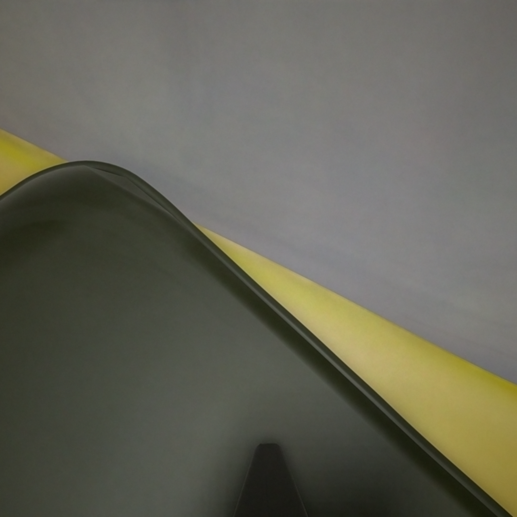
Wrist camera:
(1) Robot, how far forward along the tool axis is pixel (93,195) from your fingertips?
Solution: 5.9 cm
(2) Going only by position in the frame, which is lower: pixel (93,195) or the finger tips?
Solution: the finger tips
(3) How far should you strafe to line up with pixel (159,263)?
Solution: 2.7 cm left
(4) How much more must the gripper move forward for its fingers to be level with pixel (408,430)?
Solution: 0.9 cm
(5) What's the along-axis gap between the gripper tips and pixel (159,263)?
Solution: 4.2 cm
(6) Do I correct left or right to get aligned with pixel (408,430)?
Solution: right
